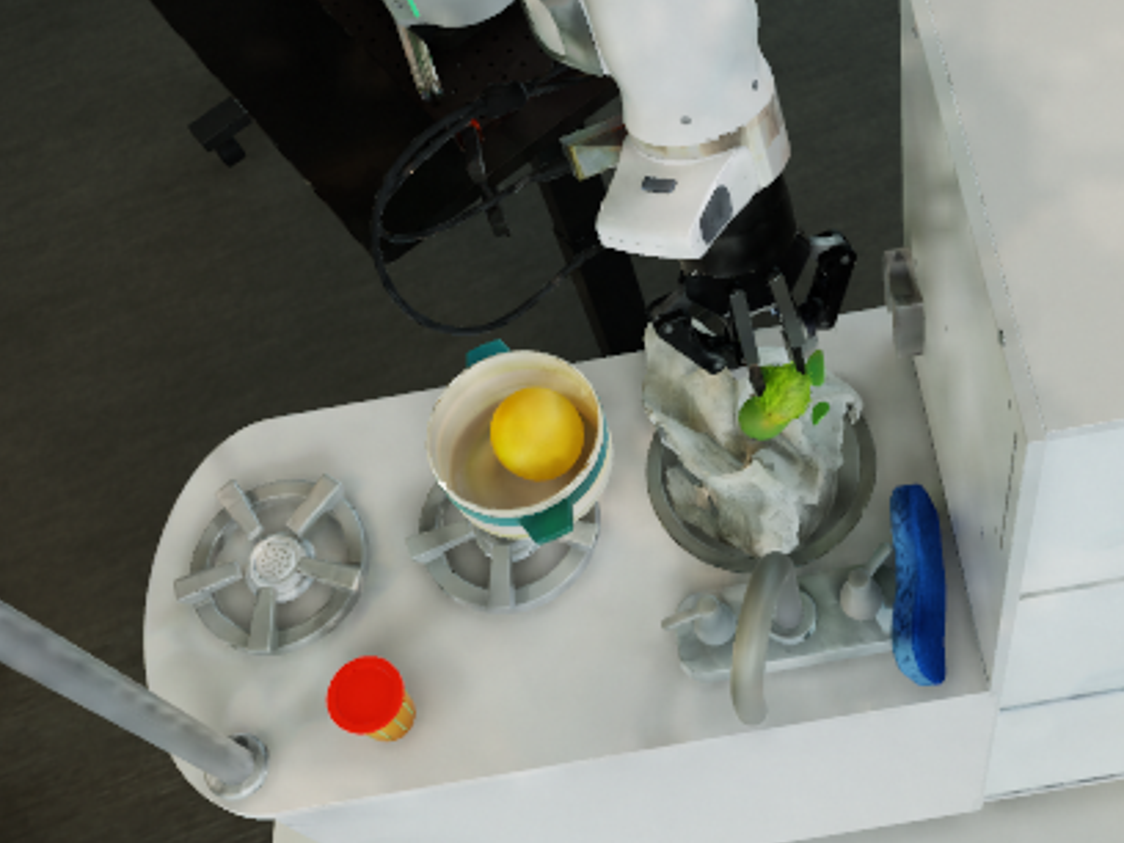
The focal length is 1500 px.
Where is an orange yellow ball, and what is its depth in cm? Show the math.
Pixel: (533, 433)
Endpoints: (504, 401), (570, 466)
Apparent span = √((570 − 504)² + (466 − 401)²) = 93 px
True span ≈ 6.4 cm
Distance from the camera = focal length × true span / apparent span = 1500 × 6.4 / 93 = 103.2 cm
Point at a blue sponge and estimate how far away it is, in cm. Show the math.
Pixel: (916, 538)
Endpoints: (917, 485), (917, 685)
Apparent span = 685 − 485 = 200 px
True span ≈ 13.0 cm
Distance from the camera = focal length × true span / apparent span = 1500 × 13.0 / 200 = 97.5 cm
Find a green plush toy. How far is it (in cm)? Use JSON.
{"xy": [775, 400], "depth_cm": 97.4}
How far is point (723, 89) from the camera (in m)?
0.799
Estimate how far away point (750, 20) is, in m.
0.792
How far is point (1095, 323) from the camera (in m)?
0.676
